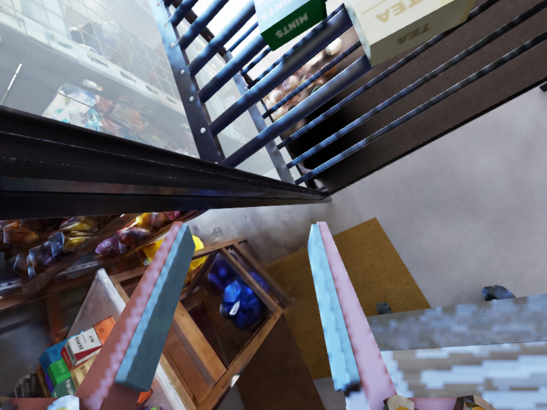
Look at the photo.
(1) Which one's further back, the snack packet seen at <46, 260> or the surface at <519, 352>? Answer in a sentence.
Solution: The snack packet seen at <46, 260> is further.
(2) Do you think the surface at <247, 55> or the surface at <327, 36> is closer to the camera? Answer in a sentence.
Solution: The surface at <327, 36> sits closer.
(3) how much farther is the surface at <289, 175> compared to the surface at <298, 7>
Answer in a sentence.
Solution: That's about 286 mm.
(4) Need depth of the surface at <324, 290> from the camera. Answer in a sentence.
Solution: Its depth is about 85 mm.
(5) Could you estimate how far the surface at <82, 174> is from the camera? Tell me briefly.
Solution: About 78 mm from the camera.
